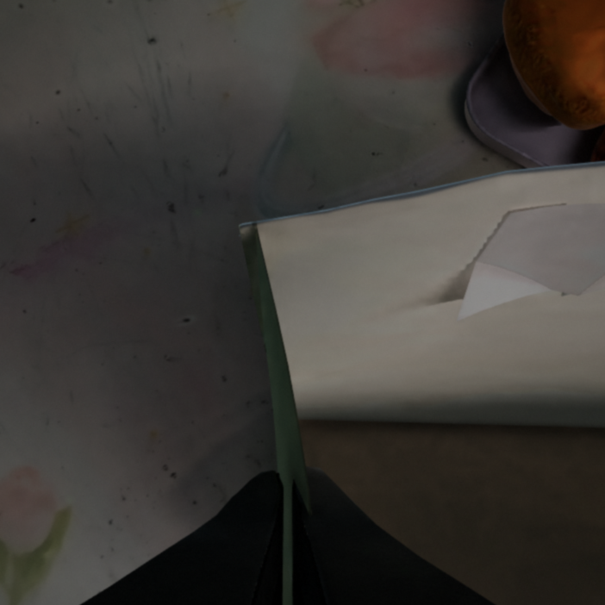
Please tell me the depth of the surface at [358, 439] as seen from the camera. [centimetres] No need to be exact.
33 centimeters

How far is the surface at [358, 439] located from the surface at [446, 7] in centimetres? No need to be exact.
31 centimeters

Depth check: is the surface at [446, 7] in front of the surface at [83, 452] from the camera's point of view? True or false?
false

